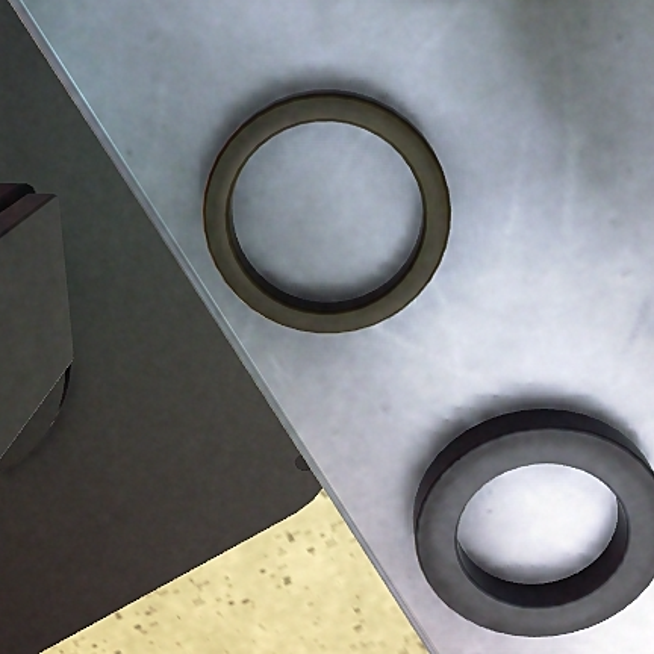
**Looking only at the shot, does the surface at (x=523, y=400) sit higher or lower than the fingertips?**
lower

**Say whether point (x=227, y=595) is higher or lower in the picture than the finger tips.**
lower

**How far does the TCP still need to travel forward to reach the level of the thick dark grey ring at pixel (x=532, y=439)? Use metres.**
0.019 m

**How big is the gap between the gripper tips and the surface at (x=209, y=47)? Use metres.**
0.040 m

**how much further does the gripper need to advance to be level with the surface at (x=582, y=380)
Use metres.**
0.026 m

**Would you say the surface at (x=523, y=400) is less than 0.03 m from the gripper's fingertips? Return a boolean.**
false

